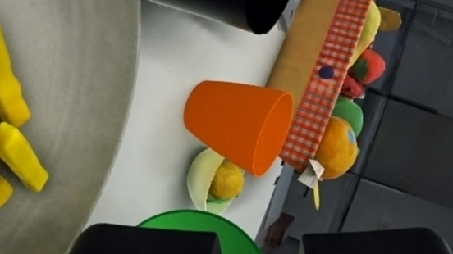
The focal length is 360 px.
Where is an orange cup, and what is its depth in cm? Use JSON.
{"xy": [242, 108], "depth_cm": 28.8}
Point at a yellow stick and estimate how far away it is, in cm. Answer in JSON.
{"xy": [12, 107], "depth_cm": 13.9}
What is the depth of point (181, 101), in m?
0.310
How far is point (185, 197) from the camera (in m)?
0.374
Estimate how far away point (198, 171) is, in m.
0.339
